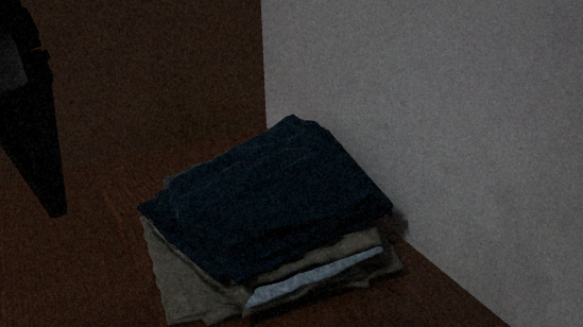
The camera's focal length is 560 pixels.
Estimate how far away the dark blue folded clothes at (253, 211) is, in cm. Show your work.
Actual size ≈ 27.0 cm
Edges: (180, 251), (352, 158)
Size in pixels = √((352 - 180)² + (251 - 158)²) = 196 px
Depth = focal length × actual size / size in pixels = 560 × 27.0 / 196 = 77.1 cm
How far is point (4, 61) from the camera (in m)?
0.208
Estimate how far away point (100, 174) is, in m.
1.016
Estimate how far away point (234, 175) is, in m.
0.772
